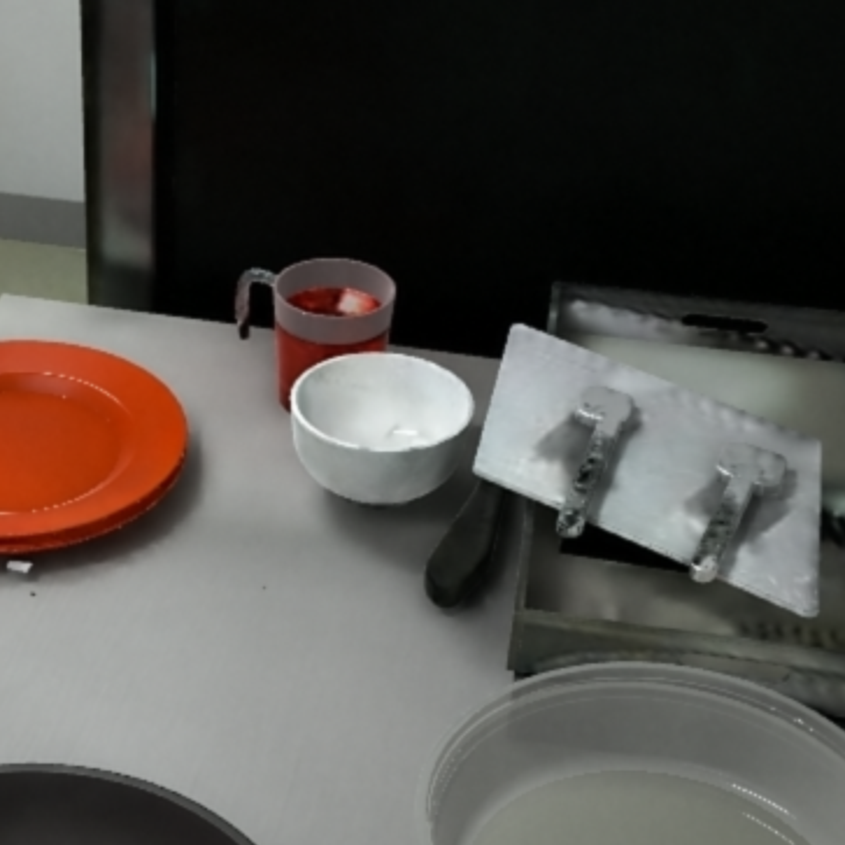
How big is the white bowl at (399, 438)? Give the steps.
Real size: about 12.4 cm
Edge pixels: (293, 430), (470, 430)
Size in the image = 470 - 293 = 177 px
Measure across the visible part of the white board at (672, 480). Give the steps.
Real size: about 23.2 cm
Edge pixels: (489, 409), (818, 537)
Size in the image = sqrt((818 - 489)^2 + (537 - 409)^2) = 353 px
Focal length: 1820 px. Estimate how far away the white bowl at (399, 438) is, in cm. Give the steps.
Distance = focal length * real size / size in the image = 1820 * 12.4 / 177 = 127.5 cm
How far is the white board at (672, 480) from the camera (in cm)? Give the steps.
Distance = focal length * real size / size in the image = 1820 * 23.2 / 353 = 119.6 cm
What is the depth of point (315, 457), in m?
1.276
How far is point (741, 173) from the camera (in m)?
1.397
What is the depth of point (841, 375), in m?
1.360
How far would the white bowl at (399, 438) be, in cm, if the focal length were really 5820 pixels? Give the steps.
Distance = focal length * real size / size in the image = 5820 * 12.4 / 177 = 407.7 cm
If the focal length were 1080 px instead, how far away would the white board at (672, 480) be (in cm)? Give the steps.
Distance = focal length * real size / size in the image = 1080 * 23.2 / 353 = 71.0 cm
